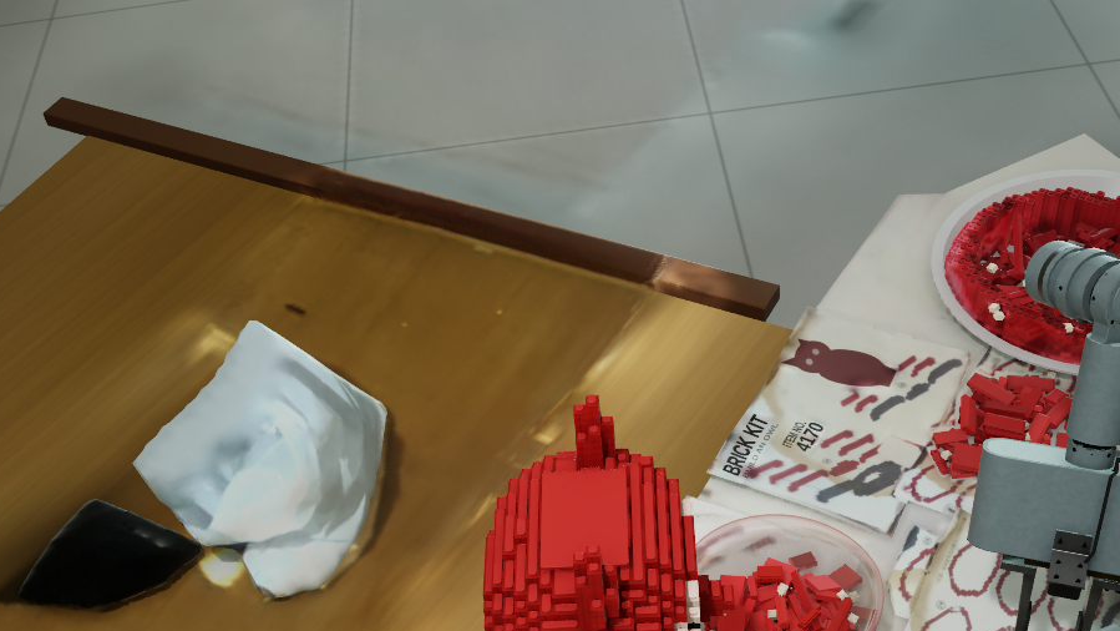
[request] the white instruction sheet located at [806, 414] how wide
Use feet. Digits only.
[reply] 0.6
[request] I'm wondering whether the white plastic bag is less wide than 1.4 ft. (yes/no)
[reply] yes
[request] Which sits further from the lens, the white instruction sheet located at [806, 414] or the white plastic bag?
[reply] white plastic bag
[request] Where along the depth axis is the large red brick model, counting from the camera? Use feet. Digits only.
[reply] 2.7
